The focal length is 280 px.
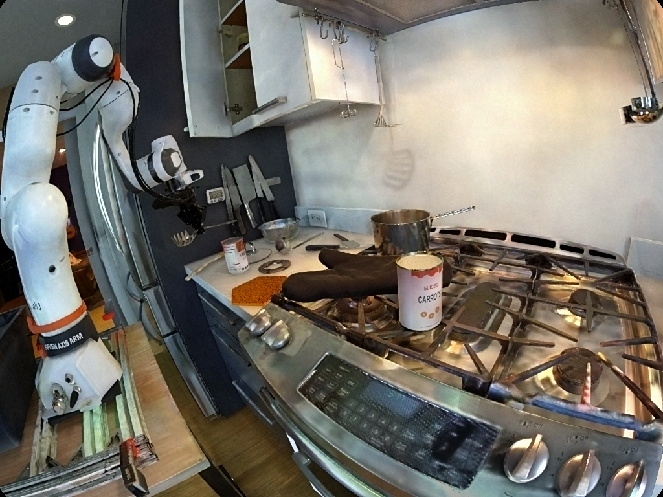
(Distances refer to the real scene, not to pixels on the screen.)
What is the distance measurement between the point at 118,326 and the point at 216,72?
41.51 inches

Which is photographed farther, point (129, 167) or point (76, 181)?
point (76, 181)

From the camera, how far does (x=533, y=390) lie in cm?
31.8

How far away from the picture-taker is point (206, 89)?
92.7 cm

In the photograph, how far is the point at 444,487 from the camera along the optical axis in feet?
0.701

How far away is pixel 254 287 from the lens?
0.782 m

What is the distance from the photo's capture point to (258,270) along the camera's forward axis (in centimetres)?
91.4

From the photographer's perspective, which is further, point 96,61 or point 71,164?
point 71,164

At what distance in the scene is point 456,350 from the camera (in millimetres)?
455

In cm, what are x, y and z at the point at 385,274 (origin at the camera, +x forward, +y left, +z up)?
(56.5, -11.0, -5.2)

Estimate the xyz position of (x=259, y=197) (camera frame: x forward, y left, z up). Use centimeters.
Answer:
(132.0, 34.9, 24.9)

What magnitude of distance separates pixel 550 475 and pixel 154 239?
1.309 m

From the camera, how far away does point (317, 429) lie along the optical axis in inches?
13.30

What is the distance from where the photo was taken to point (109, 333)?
0.574 m

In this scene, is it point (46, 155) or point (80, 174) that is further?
point (80, 174)

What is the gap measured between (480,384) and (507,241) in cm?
54.0

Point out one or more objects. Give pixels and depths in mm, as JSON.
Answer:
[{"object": "steel saucepan", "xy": [396, 238], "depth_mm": 692}, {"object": "can", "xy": [414, 292], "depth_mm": 406}, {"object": "brown oven mitt", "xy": [342, 283], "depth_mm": 558}]

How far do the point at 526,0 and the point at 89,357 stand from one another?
1.304 metres
